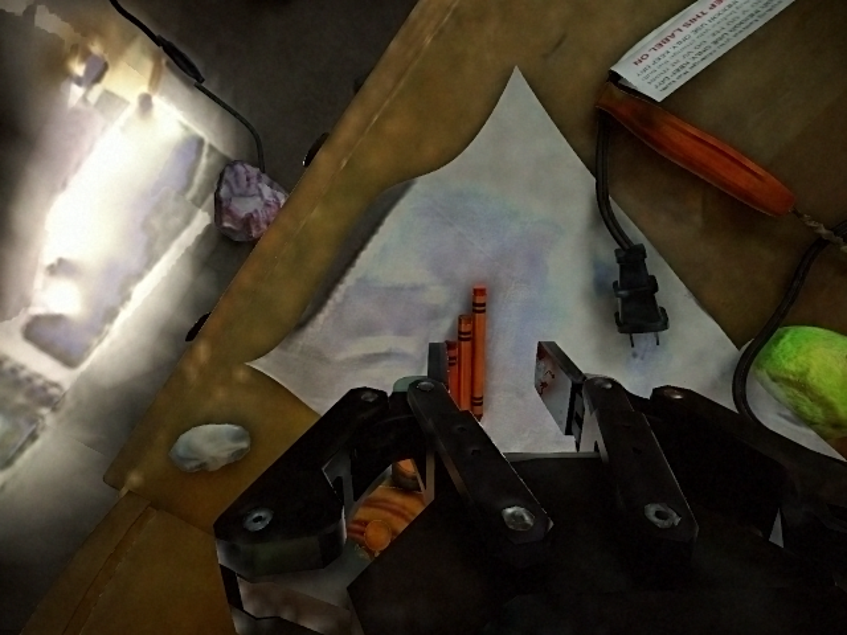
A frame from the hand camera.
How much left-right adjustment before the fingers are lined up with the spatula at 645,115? Right by 79 mm.
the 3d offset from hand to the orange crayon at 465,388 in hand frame Left by 2 mm, down by 45 mm, forward by 59 mm.
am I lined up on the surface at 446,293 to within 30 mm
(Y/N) Y.
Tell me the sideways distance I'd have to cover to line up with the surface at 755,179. Right by 140 mm.
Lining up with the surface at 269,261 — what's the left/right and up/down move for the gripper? Left by 115 mm, up by 30 mm.
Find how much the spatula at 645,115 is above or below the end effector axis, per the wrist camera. Up by 103 mm.
